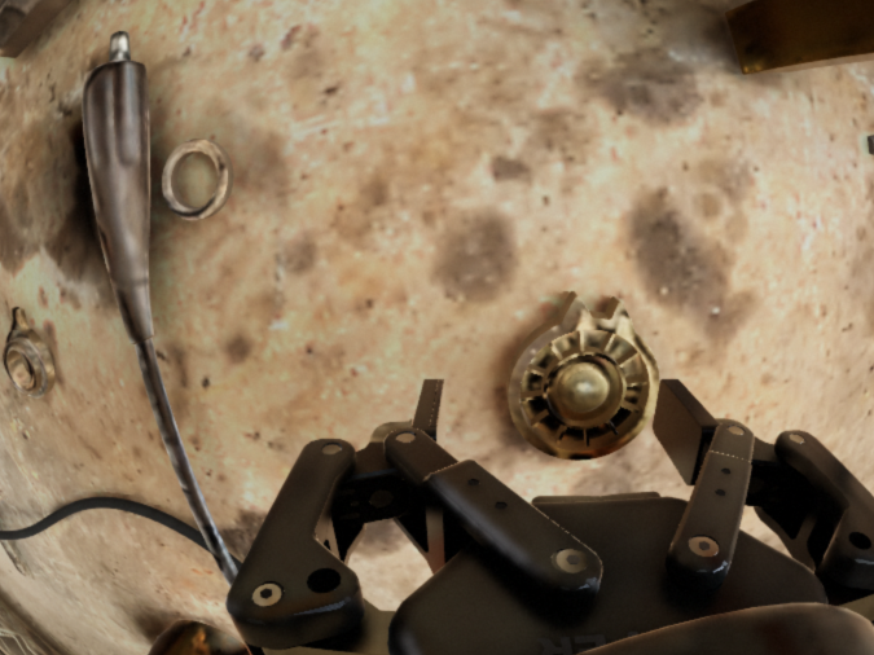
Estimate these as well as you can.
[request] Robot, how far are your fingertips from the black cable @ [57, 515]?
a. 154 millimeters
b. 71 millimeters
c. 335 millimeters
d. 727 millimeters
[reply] c.
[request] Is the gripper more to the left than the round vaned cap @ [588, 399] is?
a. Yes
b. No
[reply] a.
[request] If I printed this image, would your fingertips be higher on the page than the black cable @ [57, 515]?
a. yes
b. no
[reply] a.
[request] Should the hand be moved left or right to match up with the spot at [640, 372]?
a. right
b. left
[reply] a.
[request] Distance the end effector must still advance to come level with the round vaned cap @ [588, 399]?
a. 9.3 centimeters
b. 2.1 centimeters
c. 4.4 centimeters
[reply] b.
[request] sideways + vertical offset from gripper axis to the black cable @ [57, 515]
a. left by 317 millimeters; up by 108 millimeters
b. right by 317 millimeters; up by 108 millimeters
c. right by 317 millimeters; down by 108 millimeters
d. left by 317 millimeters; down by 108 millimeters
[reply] d.
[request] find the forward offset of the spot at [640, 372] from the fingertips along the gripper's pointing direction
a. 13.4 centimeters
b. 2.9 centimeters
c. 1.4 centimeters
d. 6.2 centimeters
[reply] b.
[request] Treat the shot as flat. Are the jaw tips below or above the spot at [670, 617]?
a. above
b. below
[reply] a.
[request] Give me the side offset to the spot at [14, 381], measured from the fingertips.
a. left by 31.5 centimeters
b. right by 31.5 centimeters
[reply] a.
